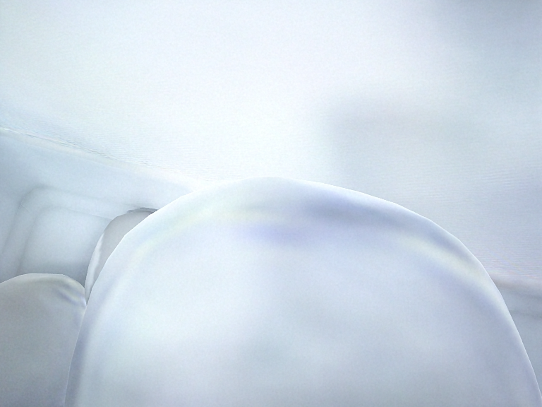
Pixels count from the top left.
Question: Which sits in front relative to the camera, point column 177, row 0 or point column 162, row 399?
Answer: Pretty sure it's point column 162, row 399.

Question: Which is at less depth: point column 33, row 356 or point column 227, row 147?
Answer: Point column 227, row 147 is nearer.

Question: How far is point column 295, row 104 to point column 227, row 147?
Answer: About 6.4 centimetres apart.

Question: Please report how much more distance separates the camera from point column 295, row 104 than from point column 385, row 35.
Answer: That's about 5.4 centimetres.

